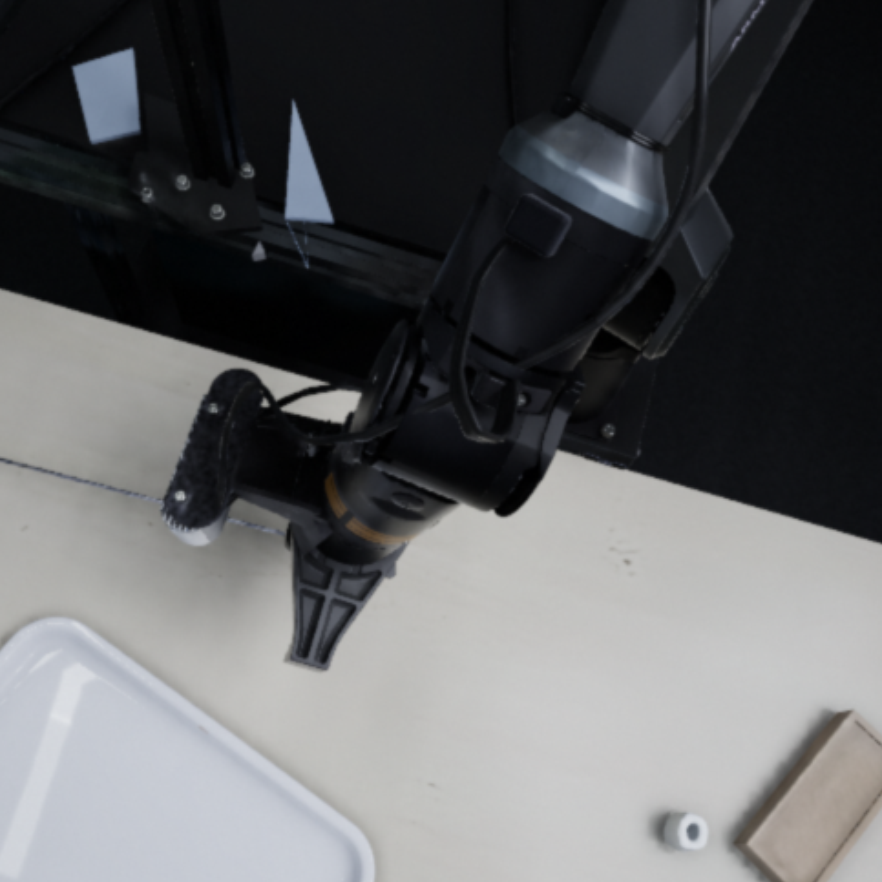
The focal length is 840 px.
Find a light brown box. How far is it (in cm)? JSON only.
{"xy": [819, 831], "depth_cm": 49.3}
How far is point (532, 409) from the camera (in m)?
0.278
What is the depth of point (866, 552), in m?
0.579
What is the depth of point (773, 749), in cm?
52.6
